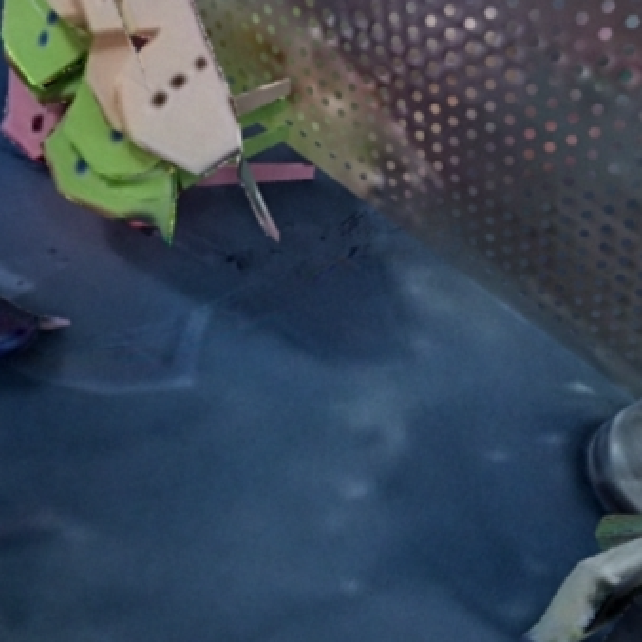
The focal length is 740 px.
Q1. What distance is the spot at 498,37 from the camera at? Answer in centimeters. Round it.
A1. 32 cm, roughly.

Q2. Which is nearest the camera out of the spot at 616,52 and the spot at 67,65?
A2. Going with the spot at 616,52.

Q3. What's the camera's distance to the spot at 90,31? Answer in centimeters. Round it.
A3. Approximately 32 cm.

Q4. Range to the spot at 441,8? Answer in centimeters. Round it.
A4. Depth: 32 cm.

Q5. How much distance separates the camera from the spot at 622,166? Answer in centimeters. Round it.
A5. It's 32 cm away.

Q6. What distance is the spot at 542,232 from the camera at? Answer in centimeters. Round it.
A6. 37 cm from the camera.

